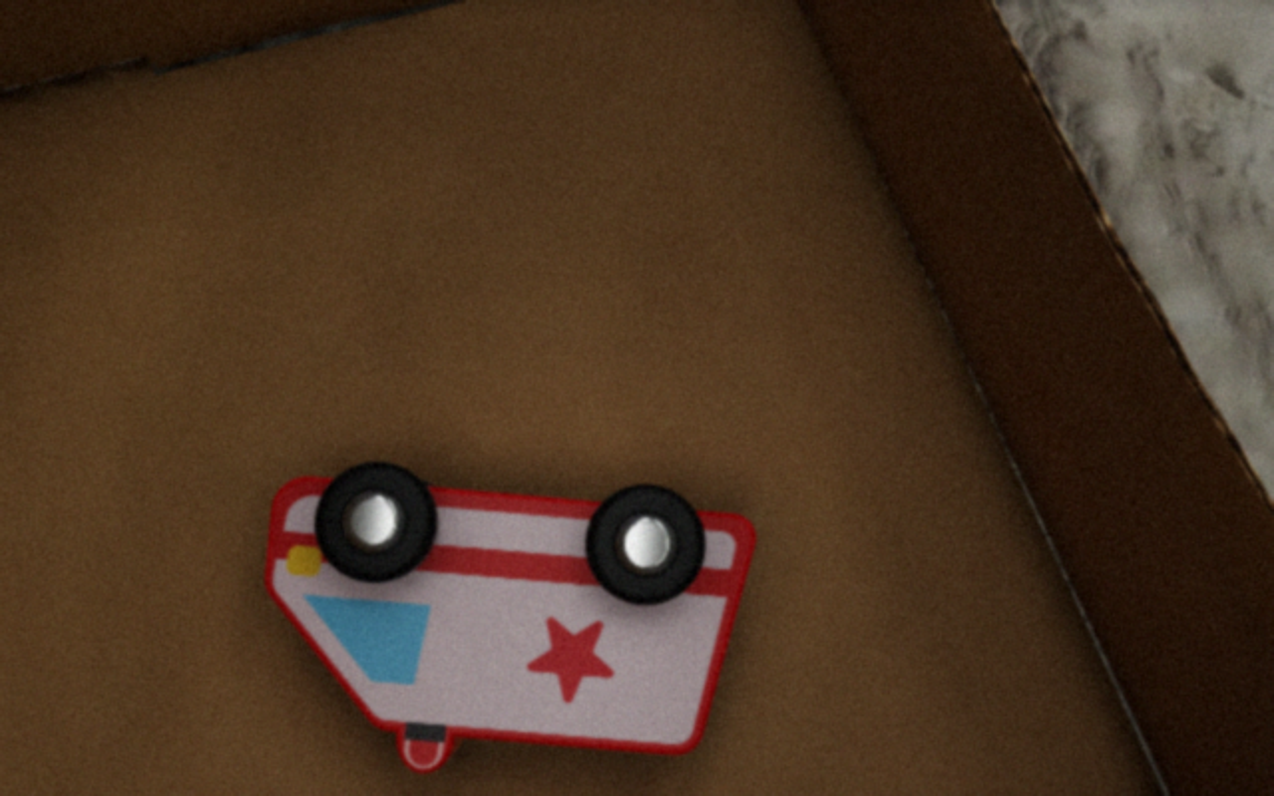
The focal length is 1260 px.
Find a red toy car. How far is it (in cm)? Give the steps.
Pixel: (496, 631)
Endpoints: (279, 607), (728, 644)
Size in pixels = √((728 - 279)² + (644 - 607)²) = 451 px
Physical size ≈ 6.2 cm
Distance = focal length × physical size / size in pixels = 1260 × 6.2 / 451 = 17.3 cm
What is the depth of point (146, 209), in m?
0.220
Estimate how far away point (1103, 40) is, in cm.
24.8
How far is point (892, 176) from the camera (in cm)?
22.3
